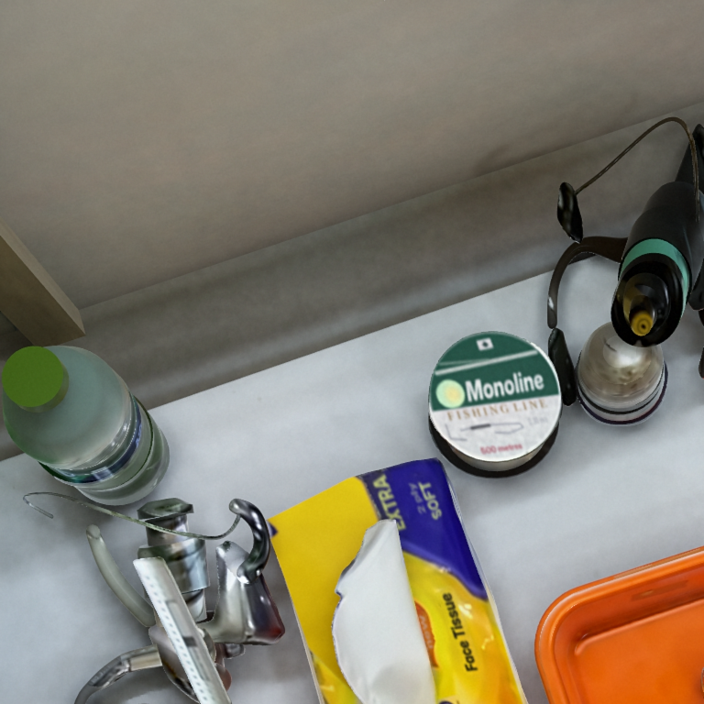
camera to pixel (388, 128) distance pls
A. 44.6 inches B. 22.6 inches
A. 44.6 inches
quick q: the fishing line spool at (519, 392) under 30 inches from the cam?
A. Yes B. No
B. No
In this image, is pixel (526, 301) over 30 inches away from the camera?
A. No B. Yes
B. Yes
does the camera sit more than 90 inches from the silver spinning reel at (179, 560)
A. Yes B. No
B. No
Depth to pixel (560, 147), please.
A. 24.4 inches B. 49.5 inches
B. 49.5 inches
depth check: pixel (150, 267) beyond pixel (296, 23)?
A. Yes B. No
A. Yes
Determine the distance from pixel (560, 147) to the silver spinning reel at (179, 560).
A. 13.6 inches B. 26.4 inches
A. 13.6 inches
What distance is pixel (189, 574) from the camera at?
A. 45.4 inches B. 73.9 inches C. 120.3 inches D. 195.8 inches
A. 45.4 inches
